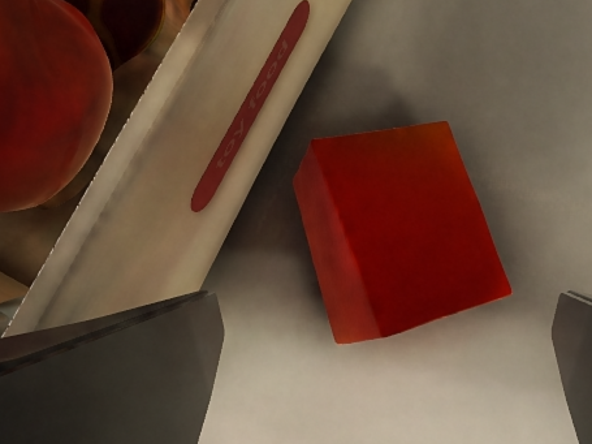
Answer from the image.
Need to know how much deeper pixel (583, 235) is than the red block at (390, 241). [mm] My estimate is 26 mm.
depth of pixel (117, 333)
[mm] Pixel (117, 333) sits about 84 mm away.
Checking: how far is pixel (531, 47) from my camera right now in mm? Its depth is about 168 mm.
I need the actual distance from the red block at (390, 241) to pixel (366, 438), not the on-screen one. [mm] It's about 57 mm.
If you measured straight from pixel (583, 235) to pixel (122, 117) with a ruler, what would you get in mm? Straight line: 117 mm.
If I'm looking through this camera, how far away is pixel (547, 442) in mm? 159 mm, roughly.
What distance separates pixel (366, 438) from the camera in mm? Somewhere near 167 mm.
